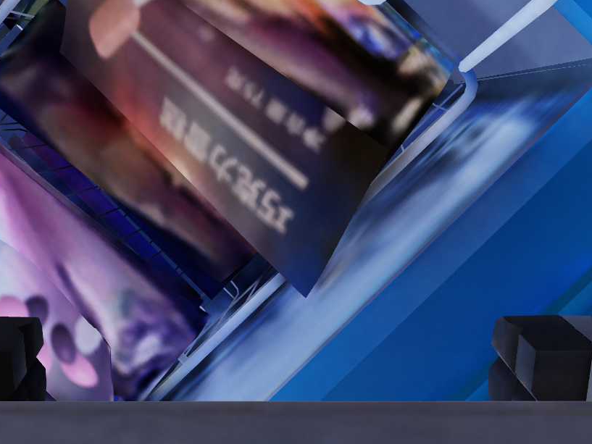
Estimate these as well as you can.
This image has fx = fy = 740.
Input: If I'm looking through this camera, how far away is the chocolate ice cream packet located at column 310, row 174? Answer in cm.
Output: Roughly 31.8 centimetres
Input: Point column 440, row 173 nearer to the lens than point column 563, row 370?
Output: No
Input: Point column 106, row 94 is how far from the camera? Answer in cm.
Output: Roughly 34.5 centimetres
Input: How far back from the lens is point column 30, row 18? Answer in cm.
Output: Roughly 43.9 centimetres
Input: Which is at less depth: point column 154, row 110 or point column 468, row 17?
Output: Point column 154, row 110
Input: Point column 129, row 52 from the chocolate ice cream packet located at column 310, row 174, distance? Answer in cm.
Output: Roughly 10.0 centimetres
